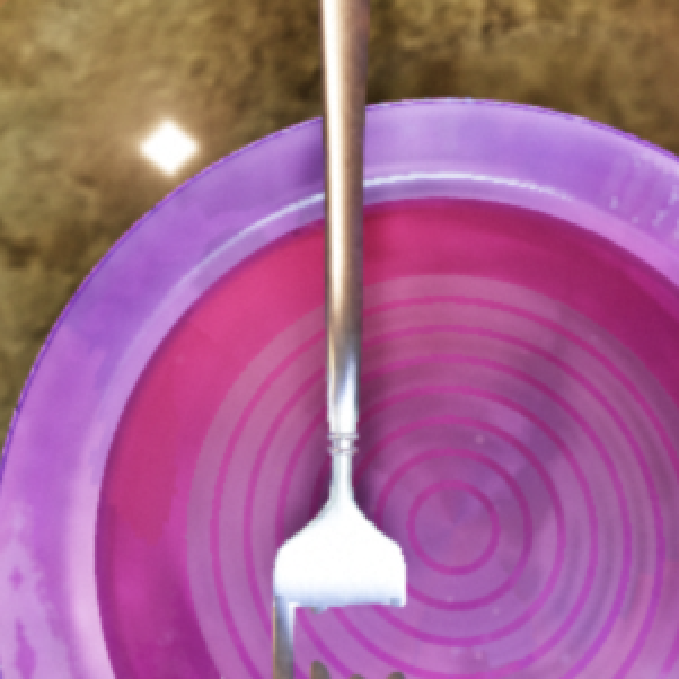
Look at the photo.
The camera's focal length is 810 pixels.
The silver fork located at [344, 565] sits 17.2cm from the camera.
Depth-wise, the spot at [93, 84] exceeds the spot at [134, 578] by 3.4cm.
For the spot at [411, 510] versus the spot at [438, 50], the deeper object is the spot at [438, 50].
